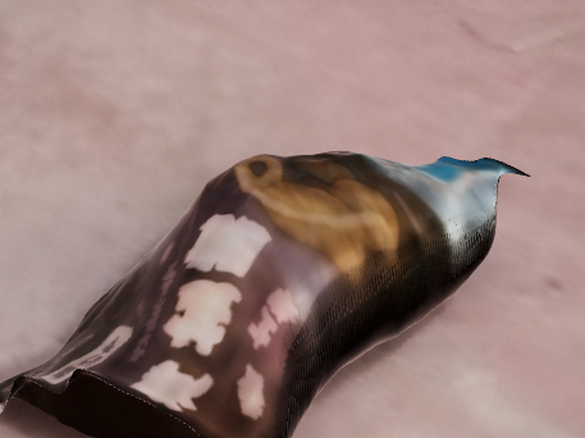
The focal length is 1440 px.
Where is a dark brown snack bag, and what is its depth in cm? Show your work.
Pixel: (280, 318)
Edges: (183, 212), (336, 373)
Apparent span = √((336 − 183)² + (373 − 212)²) = 222 px
Physical span ≈ 7.0 cm
Depth = focal length × physical span / apparent span = 1440 × 7.0 / 222 = 45.4 cm
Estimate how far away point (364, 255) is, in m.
0.46
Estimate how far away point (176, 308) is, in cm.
43.7
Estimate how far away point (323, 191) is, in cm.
46.2
